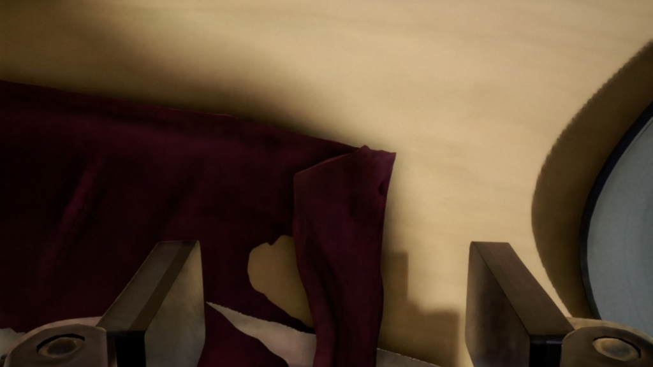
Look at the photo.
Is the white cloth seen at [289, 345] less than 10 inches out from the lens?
yes
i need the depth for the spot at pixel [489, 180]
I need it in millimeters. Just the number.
160
